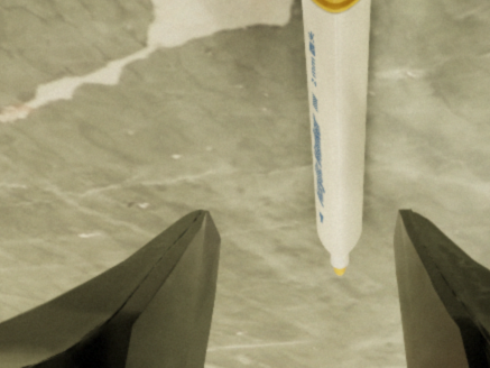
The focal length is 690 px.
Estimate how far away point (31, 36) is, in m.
0.150
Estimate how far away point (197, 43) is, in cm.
15.1
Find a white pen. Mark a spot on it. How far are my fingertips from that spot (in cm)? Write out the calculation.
Where the fingertips would meet: pixel (304, 207), depth ≈ 14.2 cm
White pen: pixel (342, 34), depth ≈ 13.1 cm
Forward = object depth − fingertip depth = 13.1 − 14.2 = -1.1 cm
Right of the fingertips ≈ 0.8 cm
Down from the fingertips ≈ -3.4 cm
Straight-line distance = √(forward² + right² + down²) = √((-1.1)² + 0.8² + (-3.4)²) = 3.7 cm
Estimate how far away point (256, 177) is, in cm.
18.7
